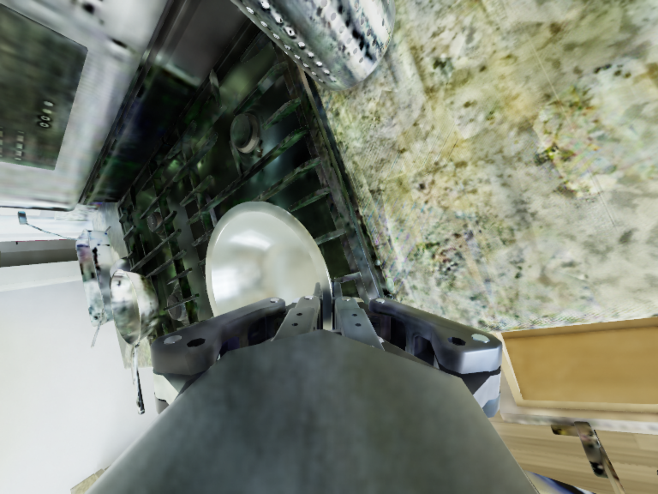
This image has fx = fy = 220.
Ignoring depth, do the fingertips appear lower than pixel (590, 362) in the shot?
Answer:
No.
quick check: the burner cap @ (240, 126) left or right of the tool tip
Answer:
left
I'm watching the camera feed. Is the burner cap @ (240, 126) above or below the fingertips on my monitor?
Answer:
The burner cap @ (240, 126) appears above the fingertips in the image.
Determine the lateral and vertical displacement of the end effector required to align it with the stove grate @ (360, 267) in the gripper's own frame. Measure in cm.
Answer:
That's 4.0 centimetres to the right and 0.0 centimetres up.
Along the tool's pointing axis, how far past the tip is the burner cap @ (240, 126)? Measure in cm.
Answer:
25.2 centimetres along the approach axis.
